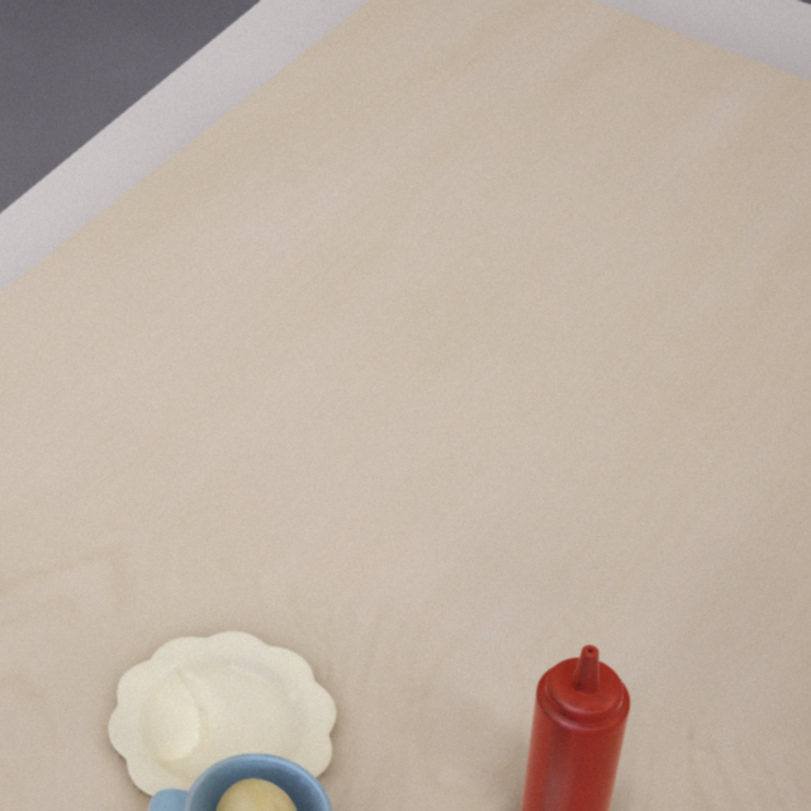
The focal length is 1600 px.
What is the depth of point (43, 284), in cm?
92.8
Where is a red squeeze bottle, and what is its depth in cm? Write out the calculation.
Location: (567, 764)
Opposite edges: (532, 724), (624, 737)
Apparent span = √((624 − 532)² + (737 − 724)²) = 93 px
Real span ≈ 3.4 cm
Depth = focal length × real span / apparent span = 1600 × 3.4 / 93 = 58.5 cm
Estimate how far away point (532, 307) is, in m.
0.913
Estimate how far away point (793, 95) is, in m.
1.086
